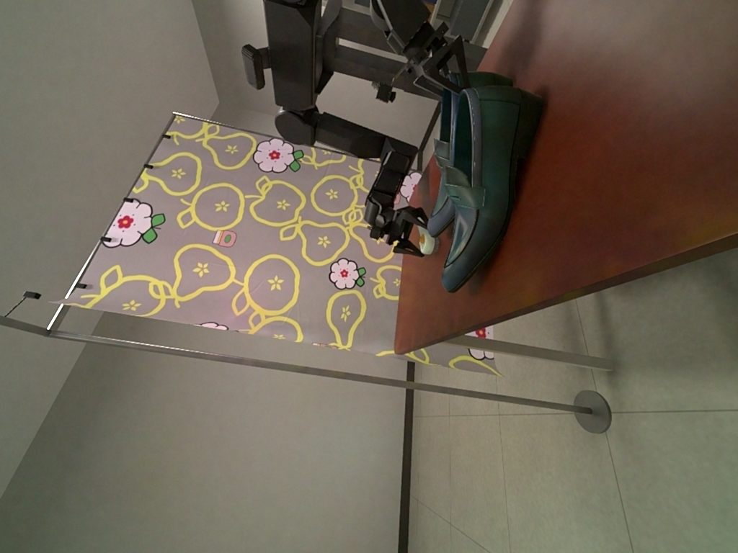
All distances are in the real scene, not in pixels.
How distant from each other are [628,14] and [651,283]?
3.056 ft

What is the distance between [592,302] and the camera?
1.110 metres

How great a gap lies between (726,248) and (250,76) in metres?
0.933

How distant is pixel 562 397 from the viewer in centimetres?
116.5

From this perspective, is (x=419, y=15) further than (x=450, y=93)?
No

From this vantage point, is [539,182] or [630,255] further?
[539,182]

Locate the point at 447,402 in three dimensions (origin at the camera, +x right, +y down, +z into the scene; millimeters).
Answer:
(570, 913, 2117)

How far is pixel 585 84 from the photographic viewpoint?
33.0 cm

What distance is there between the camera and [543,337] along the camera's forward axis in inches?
52.02

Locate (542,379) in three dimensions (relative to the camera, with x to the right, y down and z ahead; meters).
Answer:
(0.759, 0.453, 1.284)

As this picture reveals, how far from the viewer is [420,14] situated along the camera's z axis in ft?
1.446

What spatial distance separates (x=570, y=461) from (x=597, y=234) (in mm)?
1198

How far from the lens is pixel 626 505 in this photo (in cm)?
87.2

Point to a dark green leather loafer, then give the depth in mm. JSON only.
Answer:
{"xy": [478, 227], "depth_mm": 435}

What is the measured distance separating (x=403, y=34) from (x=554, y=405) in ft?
3.738

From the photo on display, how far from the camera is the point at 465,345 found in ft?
3.008

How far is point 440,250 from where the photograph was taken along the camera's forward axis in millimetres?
693

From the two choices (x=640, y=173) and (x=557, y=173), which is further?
(x=557, y=173)
